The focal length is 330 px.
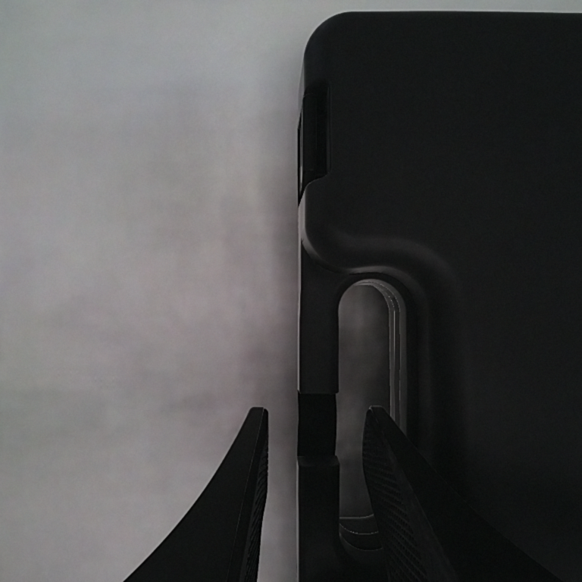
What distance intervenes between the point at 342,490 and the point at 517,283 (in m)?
0.111

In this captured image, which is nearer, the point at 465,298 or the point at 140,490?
the point at 465,298

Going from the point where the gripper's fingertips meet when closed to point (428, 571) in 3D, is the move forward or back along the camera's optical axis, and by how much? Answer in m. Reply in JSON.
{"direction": "back", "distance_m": 0.050}

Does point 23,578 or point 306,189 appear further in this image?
point 23,578

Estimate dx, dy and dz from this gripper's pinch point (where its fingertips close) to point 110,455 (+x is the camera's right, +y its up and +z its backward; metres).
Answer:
(-0.089, -0.027, -0.034)

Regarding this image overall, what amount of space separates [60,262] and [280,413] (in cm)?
12.4

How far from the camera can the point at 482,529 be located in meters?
0.065

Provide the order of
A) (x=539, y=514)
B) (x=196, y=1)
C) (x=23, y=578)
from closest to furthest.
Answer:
(x=539, y=514)
(x=23, y=578)
(x=196, y=1)

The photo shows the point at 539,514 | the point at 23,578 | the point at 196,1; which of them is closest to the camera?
the point at 539,514

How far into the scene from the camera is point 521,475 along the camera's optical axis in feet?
0.294

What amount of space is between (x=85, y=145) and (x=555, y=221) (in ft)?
0.635

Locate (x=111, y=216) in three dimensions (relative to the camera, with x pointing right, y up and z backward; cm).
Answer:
(-8.5, 3.5, -15.7)

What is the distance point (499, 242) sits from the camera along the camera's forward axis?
0.095 metres

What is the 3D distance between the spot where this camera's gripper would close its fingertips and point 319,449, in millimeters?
12

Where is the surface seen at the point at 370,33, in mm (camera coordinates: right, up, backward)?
(24, 78, -101)

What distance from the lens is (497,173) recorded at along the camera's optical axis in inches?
3.81

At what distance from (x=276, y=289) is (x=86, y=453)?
112 millimetres

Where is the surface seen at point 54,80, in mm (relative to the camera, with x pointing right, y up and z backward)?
(-116, 103, -163)

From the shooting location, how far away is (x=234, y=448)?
89 mm

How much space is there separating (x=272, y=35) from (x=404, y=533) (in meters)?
0.205

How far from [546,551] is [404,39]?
0.150 m

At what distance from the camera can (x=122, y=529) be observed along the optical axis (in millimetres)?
145

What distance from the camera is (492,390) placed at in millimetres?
92

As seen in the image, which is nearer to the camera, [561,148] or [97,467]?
[561,148]

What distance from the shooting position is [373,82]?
0.327 ft

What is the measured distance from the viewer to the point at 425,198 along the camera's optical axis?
0.097 meters

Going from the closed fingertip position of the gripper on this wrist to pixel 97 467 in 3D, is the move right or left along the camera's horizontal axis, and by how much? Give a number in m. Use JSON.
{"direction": "left", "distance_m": 0.095}
